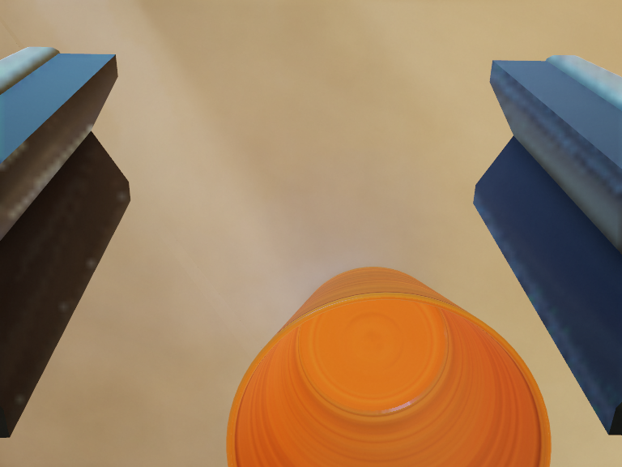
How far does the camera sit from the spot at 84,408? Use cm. 25.7
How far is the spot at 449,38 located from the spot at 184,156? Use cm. 9.8
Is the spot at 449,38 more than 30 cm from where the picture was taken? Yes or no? no
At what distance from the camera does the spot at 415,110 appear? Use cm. 23.4
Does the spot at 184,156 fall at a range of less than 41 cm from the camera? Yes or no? yes
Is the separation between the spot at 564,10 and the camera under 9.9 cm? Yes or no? no
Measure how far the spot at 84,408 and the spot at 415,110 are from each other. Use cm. 16.1
